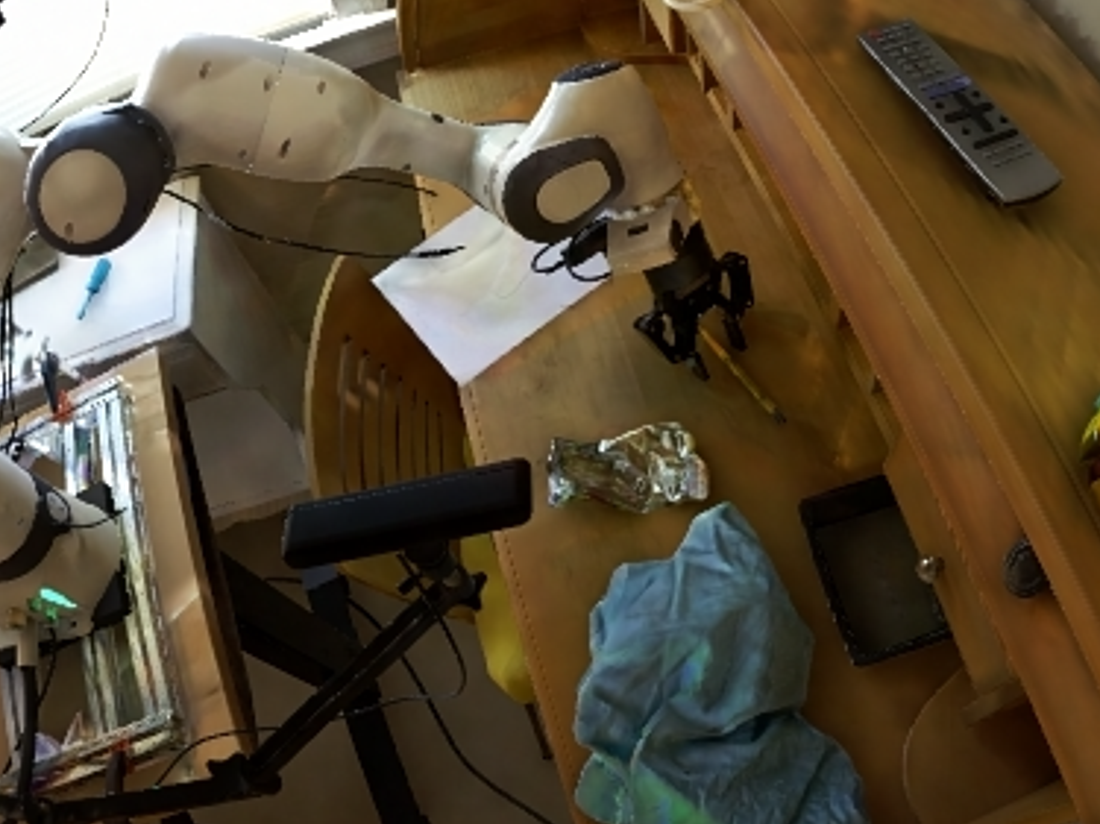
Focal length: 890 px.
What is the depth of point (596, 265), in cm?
105.0
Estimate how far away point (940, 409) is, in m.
0.520
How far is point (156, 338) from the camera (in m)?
1.143
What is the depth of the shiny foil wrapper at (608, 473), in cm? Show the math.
True size ≈ 15.4 cm
Opposite edges: (551, 481), (703, 460)
Size in the image = sqrt((703 - 551)^2 + (481 - 460)^2) = 153 px
Depth = focal length * true size / size in the image = 890 * 15.4 / 153 = 89.6 cm
